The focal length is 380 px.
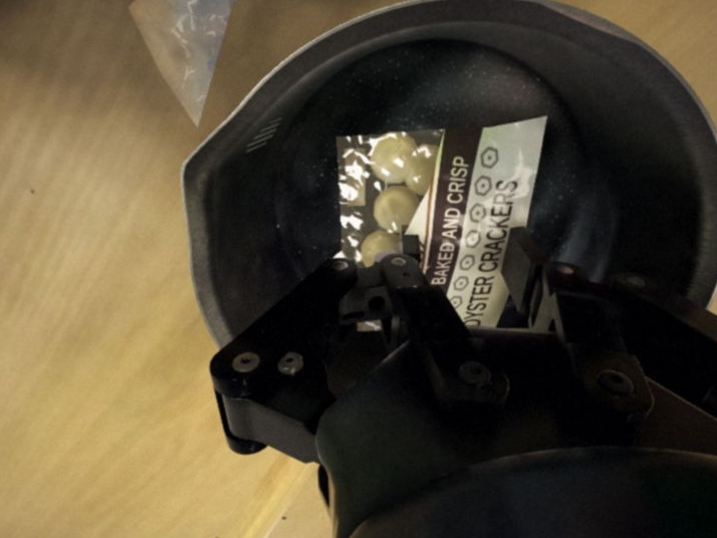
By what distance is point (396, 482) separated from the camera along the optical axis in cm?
6.2

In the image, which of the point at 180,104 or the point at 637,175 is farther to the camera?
the point at 180,104

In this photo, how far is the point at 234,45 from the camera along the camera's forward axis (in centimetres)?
17.0

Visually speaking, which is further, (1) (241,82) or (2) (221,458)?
(2) (221,458)

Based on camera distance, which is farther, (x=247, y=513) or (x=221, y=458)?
(x=221, y=458)

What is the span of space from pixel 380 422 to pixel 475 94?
5.96 inches

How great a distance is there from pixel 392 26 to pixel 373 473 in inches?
3.88

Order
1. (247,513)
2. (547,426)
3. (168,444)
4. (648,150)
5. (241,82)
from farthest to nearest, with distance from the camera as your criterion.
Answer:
(168,444) > (247,513) > (241,82) > (648,150) > (547,426)

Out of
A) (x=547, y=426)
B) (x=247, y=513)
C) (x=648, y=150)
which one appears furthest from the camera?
(x=247, y=513)

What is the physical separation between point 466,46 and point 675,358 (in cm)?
13.5

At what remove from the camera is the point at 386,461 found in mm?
65

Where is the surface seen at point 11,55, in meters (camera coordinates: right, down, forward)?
(-0.162, -0.100, 0.180)

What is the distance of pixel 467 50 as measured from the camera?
6.28 inches

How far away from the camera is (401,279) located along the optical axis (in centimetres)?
11.4

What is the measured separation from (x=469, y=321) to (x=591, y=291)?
73 millimetres

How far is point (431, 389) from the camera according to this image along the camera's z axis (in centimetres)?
7.9

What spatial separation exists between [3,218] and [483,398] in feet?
0.923

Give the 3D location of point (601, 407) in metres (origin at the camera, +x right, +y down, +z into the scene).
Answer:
(0.043, 0.024, 0.067)

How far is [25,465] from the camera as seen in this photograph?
0.347 meters

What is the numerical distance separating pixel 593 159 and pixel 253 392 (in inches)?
6.62

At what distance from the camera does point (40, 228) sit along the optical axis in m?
0.224

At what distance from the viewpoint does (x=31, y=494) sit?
14.62 inches

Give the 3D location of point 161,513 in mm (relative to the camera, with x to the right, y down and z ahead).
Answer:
(-191, 237, 370)
